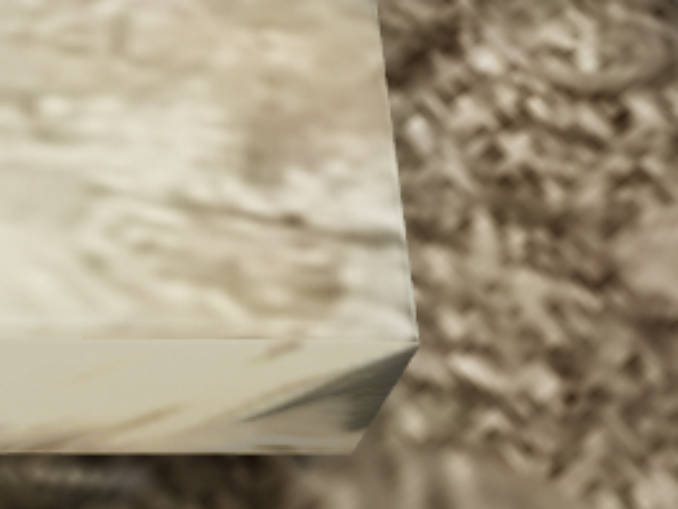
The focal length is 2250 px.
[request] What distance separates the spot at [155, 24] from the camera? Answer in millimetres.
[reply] 259
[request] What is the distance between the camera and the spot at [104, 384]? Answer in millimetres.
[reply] 251
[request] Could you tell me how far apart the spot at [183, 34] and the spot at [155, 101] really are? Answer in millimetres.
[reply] 10
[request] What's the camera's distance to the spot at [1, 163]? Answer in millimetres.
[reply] 246
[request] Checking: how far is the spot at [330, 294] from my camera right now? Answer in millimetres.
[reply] 248
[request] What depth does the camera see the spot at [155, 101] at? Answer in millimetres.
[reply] 254
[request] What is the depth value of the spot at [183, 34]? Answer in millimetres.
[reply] 259
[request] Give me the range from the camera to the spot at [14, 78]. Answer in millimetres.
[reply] 251
